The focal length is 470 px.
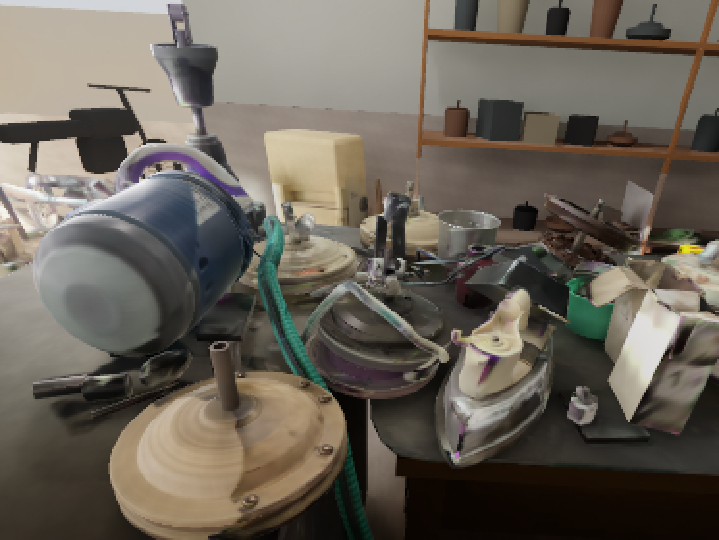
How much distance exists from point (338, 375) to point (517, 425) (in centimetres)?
20.3

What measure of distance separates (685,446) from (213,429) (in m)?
0.458

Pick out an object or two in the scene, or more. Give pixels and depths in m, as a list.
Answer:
- clothes iron (479, 405): 0.436 m
- beige disc (259, 471): 0.343 m
- large blue cylinder (166, 311): 0.479 m

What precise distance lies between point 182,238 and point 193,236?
18mm

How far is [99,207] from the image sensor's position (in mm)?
495

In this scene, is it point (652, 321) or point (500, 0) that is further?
point (500, 0)

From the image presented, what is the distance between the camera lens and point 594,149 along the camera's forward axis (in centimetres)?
200.3

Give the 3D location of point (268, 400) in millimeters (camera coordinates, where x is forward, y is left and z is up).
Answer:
(406, 77, -114)

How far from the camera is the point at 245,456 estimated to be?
35.0cm

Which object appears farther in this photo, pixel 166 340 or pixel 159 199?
pixel 159 199

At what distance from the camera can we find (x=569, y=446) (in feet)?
1.438

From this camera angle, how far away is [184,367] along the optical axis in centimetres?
52.7

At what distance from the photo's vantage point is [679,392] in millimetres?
431

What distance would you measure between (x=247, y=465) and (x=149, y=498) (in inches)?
2.74

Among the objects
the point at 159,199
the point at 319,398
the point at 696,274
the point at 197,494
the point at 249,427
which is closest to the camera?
the point at 197,494

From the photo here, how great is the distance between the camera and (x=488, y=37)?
194.3 cm

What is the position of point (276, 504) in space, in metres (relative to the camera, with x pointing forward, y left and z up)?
(0.325, 0.059, -0.168)

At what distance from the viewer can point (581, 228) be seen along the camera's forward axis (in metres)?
0.769
